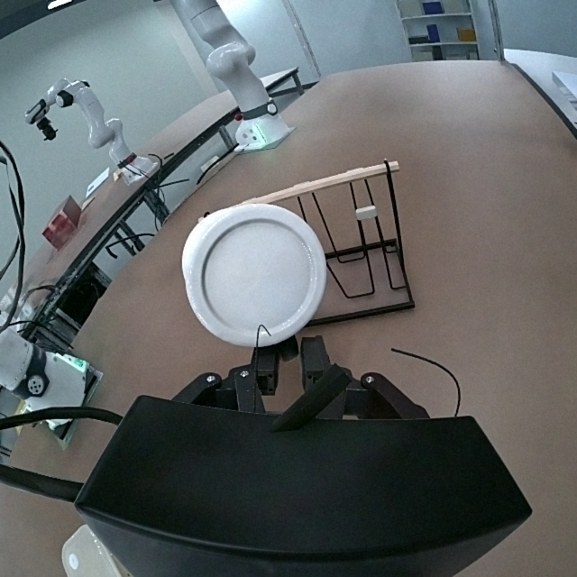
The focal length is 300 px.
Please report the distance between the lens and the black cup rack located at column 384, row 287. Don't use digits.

Forty-one centimetres.

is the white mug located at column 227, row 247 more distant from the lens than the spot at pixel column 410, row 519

Yes.

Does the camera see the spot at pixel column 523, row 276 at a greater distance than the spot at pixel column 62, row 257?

No.

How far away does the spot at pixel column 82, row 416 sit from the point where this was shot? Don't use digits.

Ten centimetres.

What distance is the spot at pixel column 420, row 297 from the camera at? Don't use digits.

Thirty-eight centimetres.

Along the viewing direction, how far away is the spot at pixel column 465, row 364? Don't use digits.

Thirty centimetres.

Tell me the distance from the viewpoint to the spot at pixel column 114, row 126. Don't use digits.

One hundred twenty-five centimetres.

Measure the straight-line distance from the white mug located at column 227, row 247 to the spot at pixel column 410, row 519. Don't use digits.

Fifteen centimetres.

